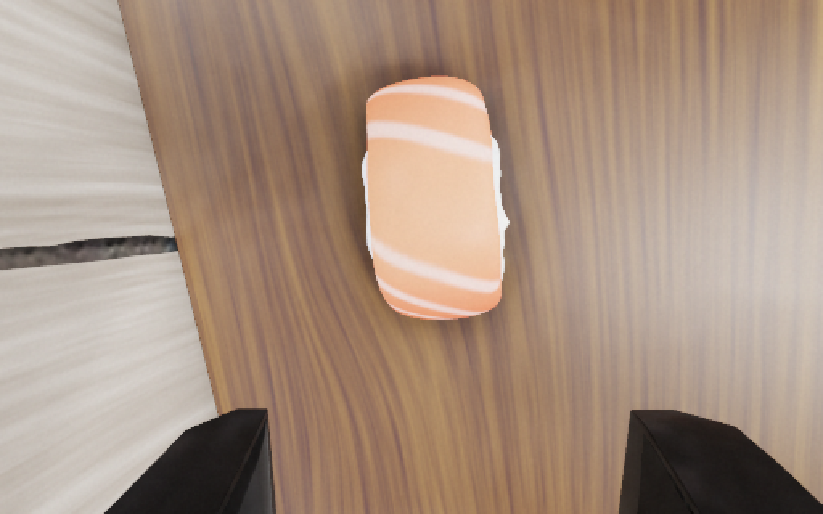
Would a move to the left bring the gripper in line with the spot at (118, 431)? yes
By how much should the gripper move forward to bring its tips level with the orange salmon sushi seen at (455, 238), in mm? The remaining forward travel before the fingers are even with the orange salmon sushi seen at (455, 238) is 59mm.
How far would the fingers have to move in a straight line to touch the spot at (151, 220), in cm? From the fingertips, the distance to the spot at (151, 220) comes to 11.1cm.
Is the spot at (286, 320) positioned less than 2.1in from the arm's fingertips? no
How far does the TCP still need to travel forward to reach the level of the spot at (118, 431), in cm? The gripper's remaining advance to be level with the spot at (118, 431) is 4.5cm.
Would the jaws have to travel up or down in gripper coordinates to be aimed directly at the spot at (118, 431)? For pointing at the spot at (118, 431), the required vertical shift in gripper coordinates is down.
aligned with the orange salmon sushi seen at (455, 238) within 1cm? no
